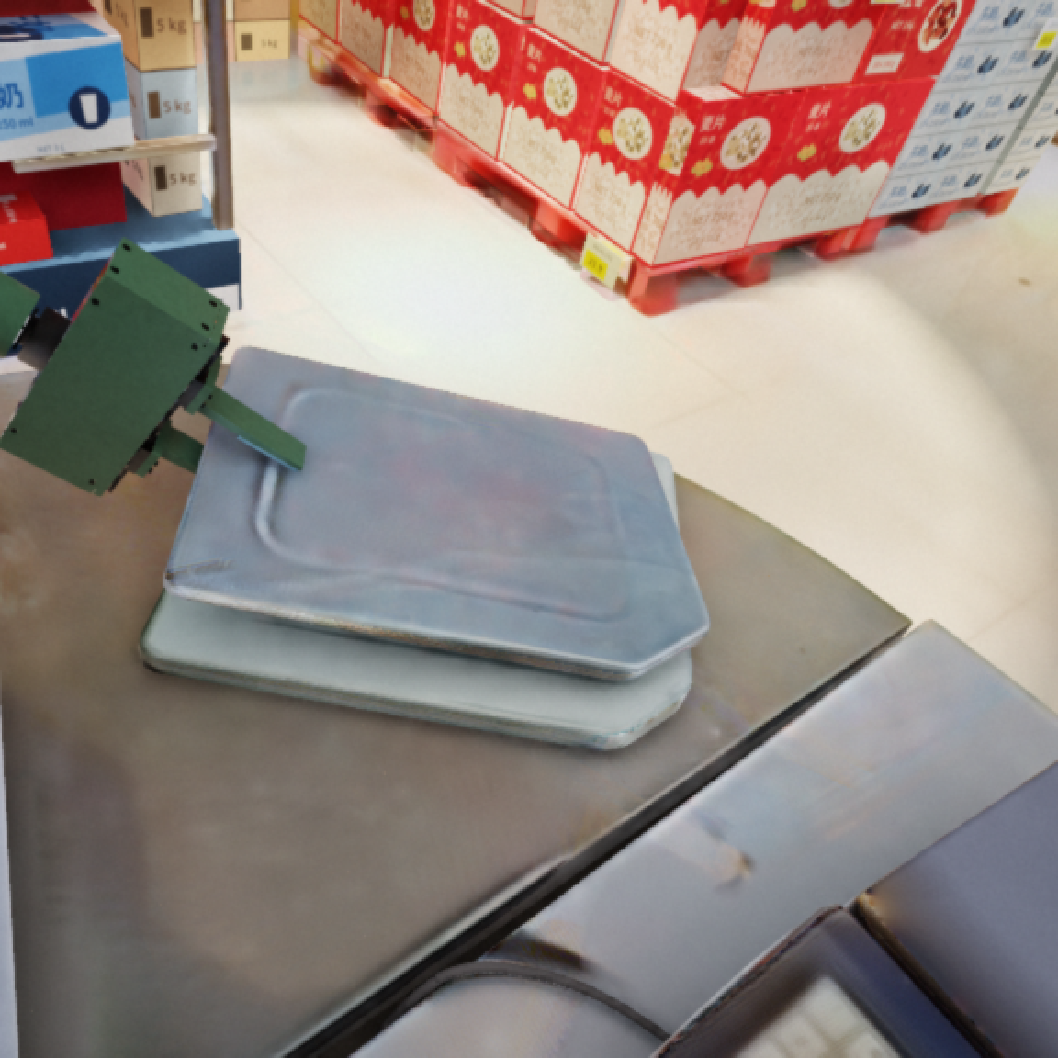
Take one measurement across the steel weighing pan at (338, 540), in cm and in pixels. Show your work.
True size ≈ 34.7 cm
Edge pixels: (197, 468), (695, 579)
Size in the image = sqrt((695 - 197)^2 + (579 - 468)^2) = 510 px
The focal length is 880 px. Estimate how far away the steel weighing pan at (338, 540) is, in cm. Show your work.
Depth = focal length * true size / size in the image = 880 * 34.7 / 510 = 59.9 cm
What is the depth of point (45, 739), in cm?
51.5
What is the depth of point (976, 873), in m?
0.379
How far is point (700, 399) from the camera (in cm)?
224.2
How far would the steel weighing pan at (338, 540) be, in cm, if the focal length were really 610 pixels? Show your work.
Depth = focal length * true size / size in the image = 610 * 34.7 / 510 = 41.5 cm
